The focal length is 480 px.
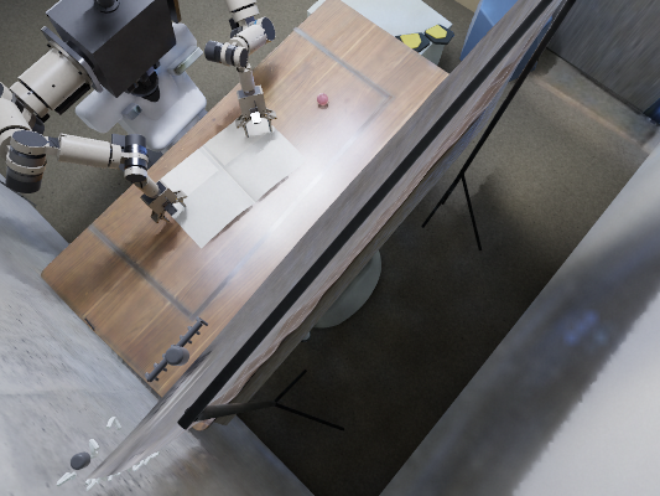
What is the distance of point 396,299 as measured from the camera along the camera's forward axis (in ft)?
7.958

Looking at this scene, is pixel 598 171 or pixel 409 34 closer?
pixel 409 34

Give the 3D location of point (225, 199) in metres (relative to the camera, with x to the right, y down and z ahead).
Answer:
(-0.350, -0.164, 1.611)

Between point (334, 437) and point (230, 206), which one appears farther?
point (334, 437)

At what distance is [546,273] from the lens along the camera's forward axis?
2.483m

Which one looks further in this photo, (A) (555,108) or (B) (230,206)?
(A) (555,108)

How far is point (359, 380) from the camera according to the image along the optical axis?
230.6 cm

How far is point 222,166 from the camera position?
166.1 cm

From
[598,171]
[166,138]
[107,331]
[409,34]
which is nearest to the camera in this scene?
[107,331]

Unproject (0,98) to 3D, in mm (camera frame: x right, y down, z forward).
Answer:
(-864, -391, 1238)

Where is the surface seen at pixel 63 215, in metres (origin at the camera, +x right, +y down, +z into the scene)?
(-1.415, -0.174, 2.519)

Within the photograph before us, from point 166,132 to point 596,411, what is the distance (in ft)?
5.609

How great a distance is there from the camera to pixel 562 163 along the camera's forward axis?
266.9 centimetres

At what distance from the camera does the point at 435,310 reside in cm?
241.4

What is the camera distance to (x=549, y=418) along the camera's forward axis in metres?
1.282

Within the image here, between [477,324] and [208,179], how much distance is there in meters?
1.498

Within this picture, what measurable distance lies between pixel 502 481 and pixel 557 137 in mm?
2076

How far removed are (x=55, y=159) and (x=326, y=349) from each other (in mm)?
1809

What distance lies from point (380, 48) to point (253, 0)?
513 mm

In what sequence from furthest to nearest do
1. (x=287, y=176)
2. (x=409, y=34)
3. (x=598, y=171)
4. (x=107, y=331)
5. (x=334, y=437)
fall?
(x=598, y=171) → (x=409, y=34) → (x=334, y=437) → (x=287, y=176) → (x=107, y=331)

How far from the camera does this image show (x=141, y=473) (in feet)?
3.110

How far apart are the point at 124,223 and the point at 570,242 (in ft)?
7.031

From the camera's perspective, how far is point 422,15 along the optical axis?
253.8 cm
